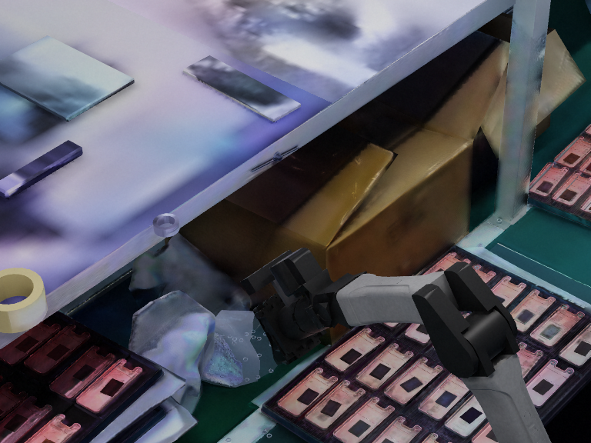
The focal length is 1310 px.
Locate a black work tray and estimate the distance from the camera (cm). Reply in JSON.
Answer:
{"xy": [412, 411], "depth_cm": 202.9}

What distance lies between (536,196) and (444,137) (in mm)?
264

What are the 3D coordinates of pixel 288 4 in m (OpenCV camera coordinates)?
(-0.010, -0.346, 2.091)

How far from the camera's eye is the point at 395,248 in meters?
2.200

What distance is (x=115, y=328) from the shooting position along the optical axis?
7.282 feet

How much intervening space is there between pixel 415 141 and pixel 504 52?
0.707 ft

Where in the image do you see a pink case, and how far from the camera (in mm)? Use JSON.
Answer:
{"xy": [329, 414], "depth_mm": 2022}

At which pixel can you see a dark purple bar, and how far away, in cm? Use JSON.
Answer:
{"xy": [68, 155], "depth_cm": 176.7}

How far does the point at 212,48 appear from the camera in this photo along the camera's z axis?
1995mm

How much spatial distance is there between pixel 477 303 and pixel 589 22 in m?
1.439

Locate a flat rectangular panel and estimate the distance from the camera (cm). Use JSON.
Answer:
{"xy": [59, 83], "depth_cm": 191.5}

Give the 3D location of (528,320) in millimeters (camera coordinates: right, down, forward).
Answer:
(385, 164, 2173)

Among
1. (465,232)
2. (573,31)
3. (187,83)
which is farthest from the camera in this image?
(573,31)

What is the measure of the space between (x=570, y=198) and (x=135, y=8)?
88.1cm

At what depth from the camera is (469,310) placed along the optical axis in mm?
1707

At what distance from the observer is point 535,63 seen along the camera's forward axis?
2207 mm

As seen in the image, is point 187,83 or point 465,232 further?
point 465,232

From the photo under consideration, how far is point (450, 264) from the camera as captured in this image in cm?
229.1

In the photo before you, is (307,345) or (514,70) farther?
(514,70)

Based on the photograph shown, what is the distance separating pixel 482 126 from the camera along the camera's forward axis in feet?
7.732

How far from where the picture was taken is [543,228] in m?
2.379
